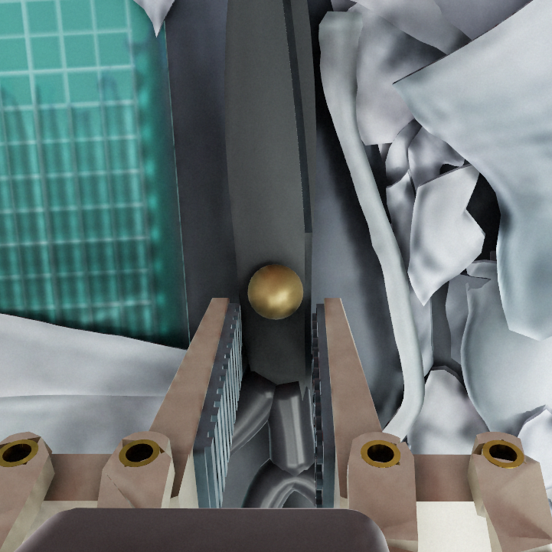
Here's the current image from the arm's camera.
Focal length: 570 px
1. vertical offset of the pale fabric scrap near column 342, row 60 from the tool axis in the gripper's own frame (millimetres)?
63 up
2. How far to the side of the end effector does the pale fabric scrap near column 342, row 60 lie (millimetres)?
18 to the right
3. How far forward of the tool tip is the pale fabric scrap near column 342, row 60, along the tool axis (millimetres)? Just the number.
46
